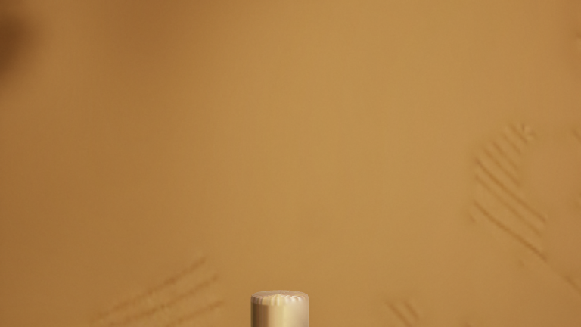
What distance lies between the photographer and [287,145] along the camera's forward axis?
20.5 cm

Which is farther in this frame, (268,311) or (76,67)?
(76,67)

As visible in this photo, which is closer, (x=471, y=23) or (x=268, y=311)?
(x=268, y=311)

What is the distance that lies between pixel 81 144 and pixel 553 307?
167 mm

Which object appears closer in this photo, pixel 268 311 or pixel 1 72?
pixel 268 311

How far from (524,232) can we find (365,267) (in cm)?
5.6

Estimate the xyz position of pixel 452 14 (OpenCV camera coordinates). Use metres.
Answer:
(0.056, -0.052, 0.212)

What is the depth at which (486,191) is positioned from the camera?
0.208m

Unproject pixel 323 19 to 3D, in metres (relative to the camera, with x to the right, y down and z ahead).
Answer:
(0.011, -0.049, 0.209)

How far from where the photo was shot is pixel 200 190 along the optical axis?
0.663 ft

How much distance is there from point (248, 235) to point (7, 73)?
9.5 cm

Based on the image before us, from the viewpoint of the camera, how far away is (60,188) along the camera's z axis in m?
0.199

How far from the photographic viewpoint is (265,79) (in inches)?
8.11

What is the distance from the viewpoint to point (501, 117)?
0.210 meters

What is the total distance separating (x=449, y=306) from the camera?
0.205 m

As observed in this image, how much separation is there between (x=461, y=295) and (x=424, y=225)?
27 mm

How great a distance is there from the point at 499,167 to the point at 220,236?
9.8 cm

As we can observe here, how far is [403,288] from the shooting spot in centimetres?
20.4

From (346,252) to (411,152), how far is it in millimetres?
40

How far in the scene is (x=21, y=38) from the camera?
202 millimetres

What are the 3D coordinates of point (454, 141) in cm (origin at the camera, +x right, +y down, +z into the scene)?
(5.6, -0.8, 20.9)
